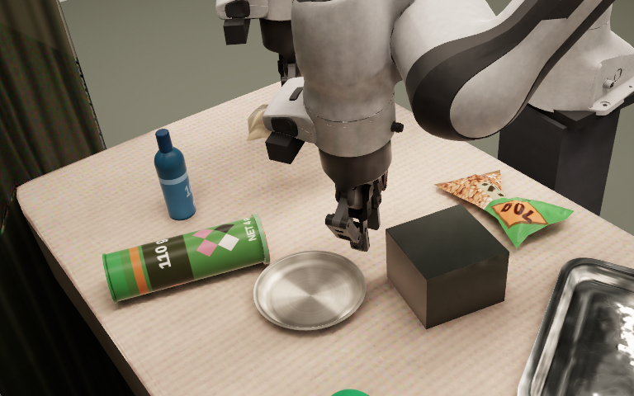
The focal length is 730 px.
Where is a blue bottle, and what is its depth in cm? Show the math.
Location: (178, 180)
Edges: (161, 187), (189, 180)
Size in the image = sqrt((189 - 161)^2 + (187 - 180)^2) = 29 px
Real size: about 4.2 cm
Distance from the camera = focal length * real size / size in the image = 730 * 4.2 / 29 = 105.7 cm
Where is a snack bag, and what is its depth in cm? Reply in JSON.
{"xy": [541, 215], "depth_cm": 98.2}
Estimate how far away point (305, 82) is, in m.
0.68
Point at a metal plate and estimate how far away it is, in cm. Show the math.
Location: (329, 289)
Edges: (253, 289), (366, 289)
Size in the image = 366 - 253 = 113 px
Real size: about 14.3 cm
Distance from the camera = focal length * real size / size in the image = 730 * 14.3 / 113 = 92.4 cm
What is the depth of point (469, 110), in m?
0.58
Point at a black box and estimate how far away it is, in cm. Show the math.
Location: (428, 252)
Edges: (392, 284), (501, 244)
Size in the image = sqrt((501 - 392)^2 + (284 - 244)^2) = 116 px
Real size: about 14.8 cm
Distance from the camera = focal length * real size / size in the image = 730 * 14.8 / 116 = 93.1 cm
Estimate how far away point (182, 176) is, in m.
1.04
